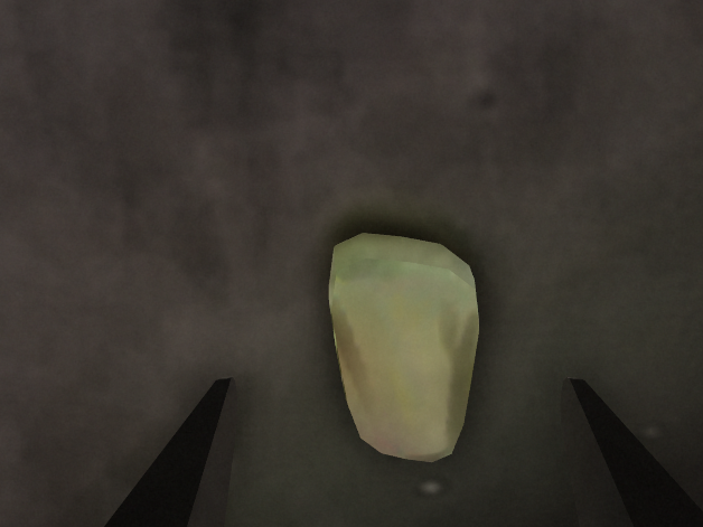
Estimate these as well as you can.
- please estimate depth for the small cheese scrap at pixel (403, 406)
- 11.3 centimetres
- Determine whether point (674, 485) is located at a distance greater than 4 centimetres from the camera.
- yes
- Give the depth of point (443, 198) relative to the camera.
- 10.2 centimetres
